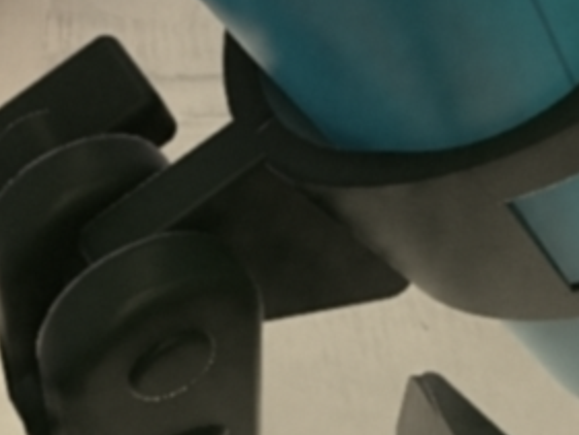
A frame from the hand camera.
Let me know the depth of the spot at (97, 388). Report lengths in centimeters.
10.9 cm
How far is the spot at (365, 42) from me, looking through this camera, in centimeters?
8.9 cm
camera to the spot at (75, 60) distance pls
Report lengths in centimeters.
12.4 cm
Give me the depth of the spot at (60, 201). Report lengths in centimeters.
11.1 cm
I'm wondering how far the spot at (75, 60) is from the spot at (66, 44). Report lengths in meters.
0.430 m
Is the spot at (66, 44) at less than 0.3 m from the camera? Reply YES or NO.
NO
